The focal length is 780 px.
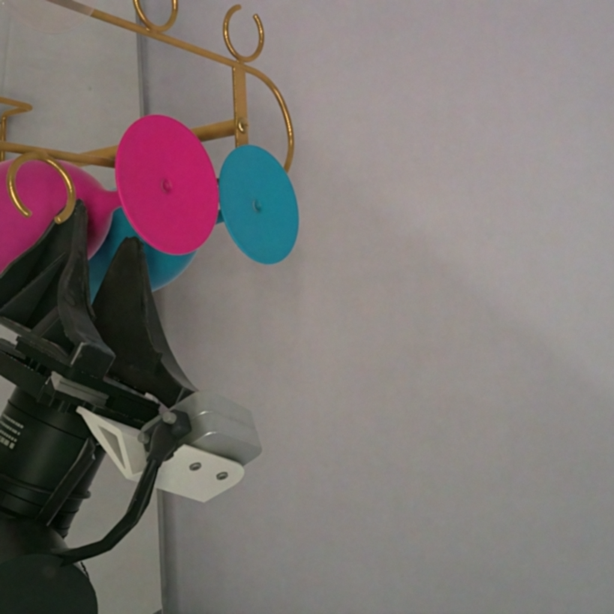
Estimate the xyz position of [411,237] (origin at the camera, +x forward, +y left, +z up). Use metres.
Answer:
(0.736, -0.099, 0.066)

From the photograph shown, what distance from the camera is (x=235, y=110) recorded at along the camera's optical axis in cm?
48.3

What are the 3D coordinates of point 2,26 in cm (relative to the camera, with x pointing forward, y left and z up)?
(71.9, 28.2, 26.0)

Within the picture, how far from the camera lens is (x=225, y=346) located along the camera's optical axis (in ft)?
2.88

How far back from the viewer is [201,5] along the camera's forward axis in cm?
86.1

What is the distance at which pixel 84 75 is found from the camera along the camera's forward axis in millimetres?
797

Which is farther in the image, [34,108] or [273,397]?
[273,397]

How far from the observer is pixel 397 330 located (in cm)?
75.1

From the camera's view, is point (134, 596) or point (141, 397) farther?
point (134, 596)

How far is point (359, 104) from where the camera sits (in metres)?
0.76

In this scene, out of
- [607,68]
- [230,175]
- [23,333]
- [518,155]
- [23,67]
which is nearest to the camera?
[23,333]

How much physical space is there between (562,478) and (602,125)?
0.30 m

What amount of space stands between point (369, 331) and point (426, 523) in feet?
0.63

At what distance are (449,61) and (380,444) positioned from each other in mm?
369

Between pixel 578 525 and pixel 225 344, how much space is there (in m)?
0.41

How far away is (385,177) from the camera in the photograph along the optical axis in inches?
29.40

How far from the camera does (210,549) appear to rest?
3.001ft
